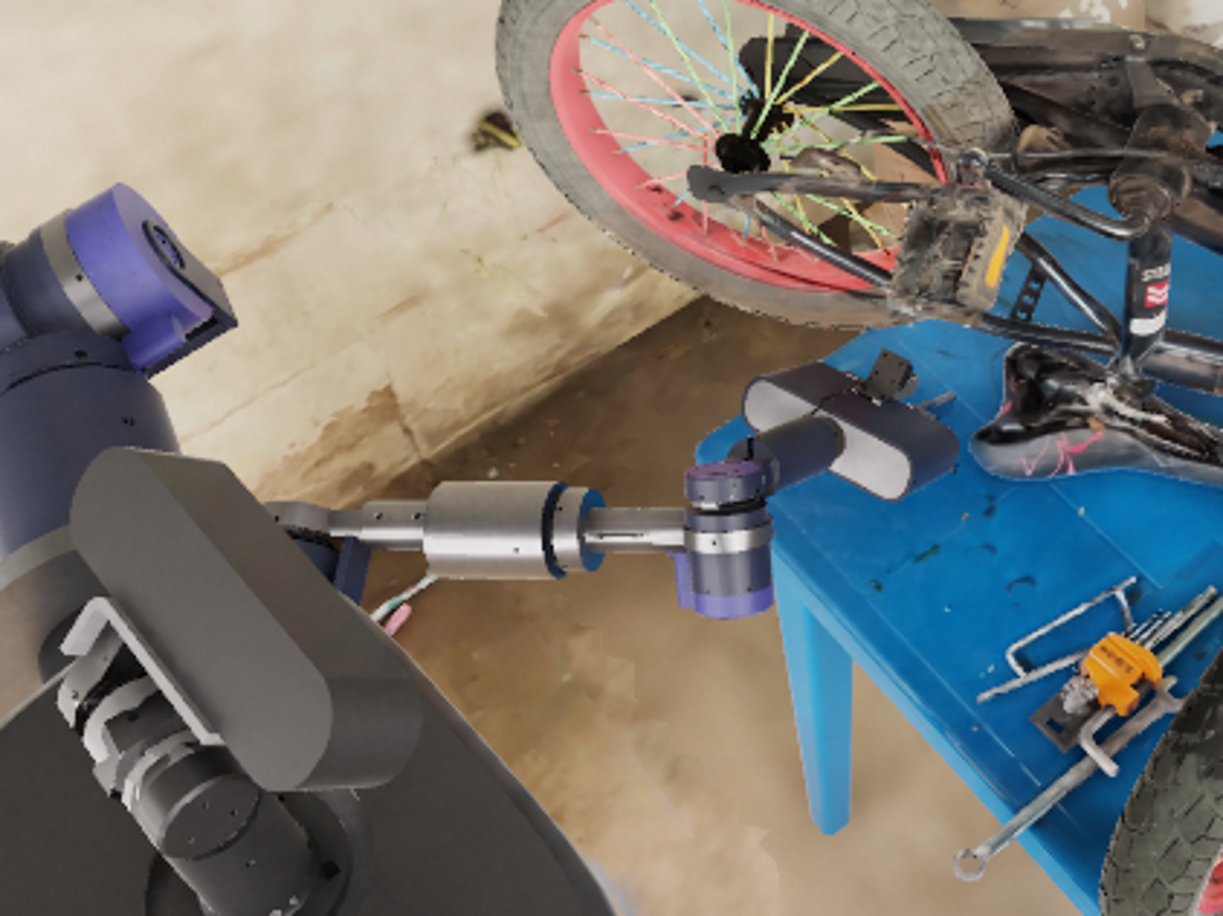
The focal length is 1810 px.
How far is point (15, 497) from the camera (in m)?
0.913
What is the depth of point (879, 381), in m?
1.464
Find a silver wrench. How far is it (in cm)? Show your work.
Position in the image: (1062, 784)
Edge pixels: (956, 875), (1089, 755)
Size in pixels = sqrt((1089 - 956)^2 + (875 - 755)^2) = 179 px
Real size: about 13.7 cm
Distance = focal length * real size / size in pixels = 1810 * 13.7 / 179 = 138.5 cm
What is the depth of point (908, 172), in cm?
203.9
